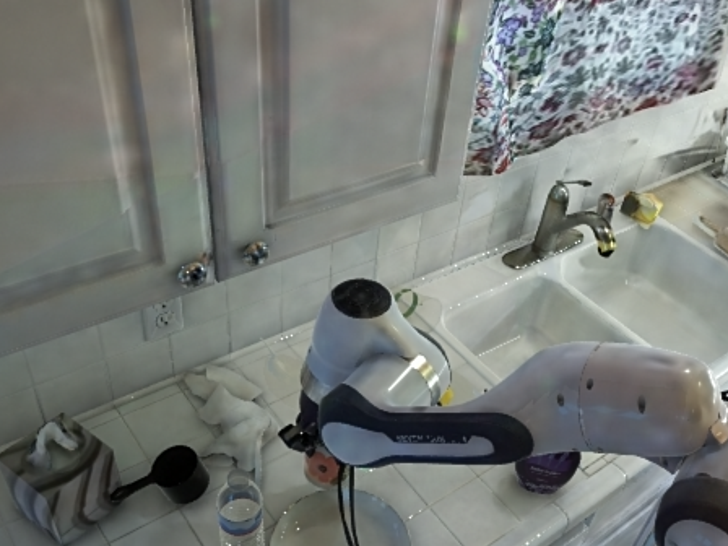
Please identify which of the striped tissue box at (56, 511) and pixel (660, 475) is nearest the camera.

the striped tissue box at (56, 511)

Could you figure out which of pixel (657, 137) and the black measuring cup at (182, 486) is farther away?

pixel (657, 137)

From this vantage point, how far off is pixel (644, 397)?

0.66 m

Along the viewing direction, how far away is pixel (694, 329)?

1.95 m

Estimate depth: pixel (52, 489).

1.10 m

